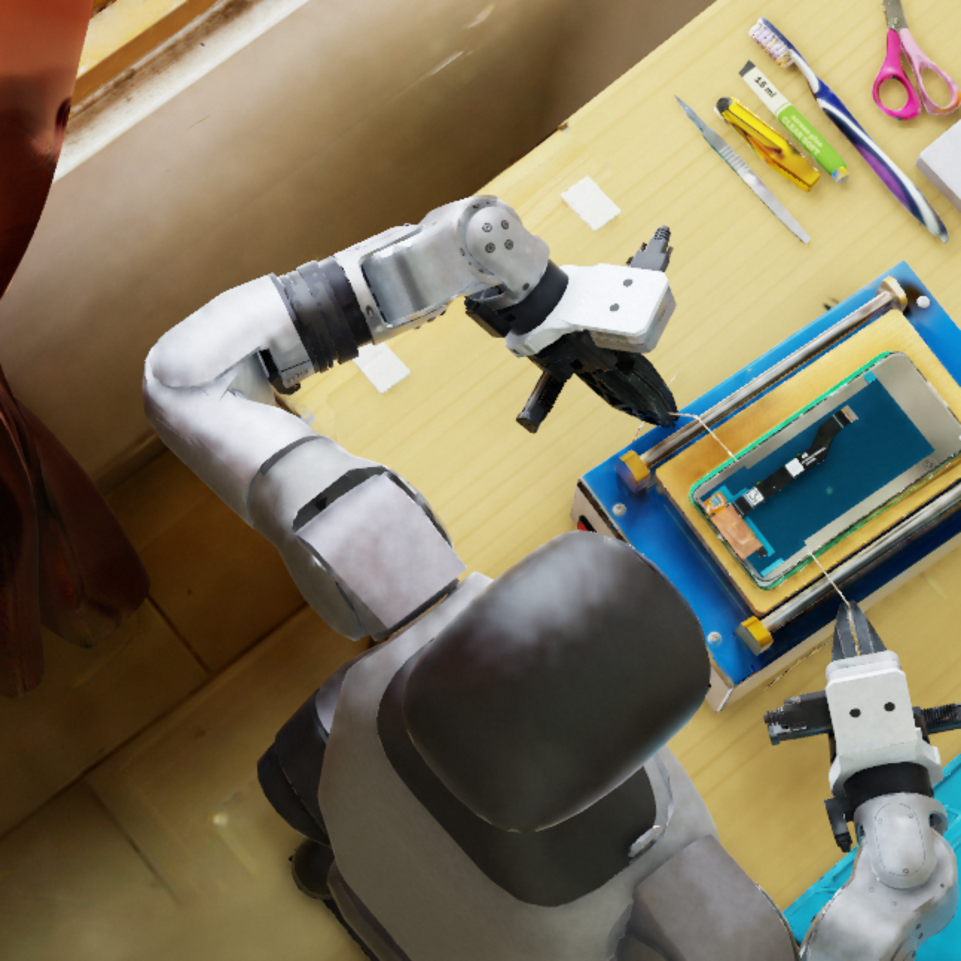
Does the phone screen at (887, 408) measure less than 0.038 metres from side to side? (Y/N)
N
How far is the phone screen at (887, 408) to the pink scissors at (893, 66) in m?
0.30
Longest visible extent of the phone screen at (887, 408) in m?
0.17
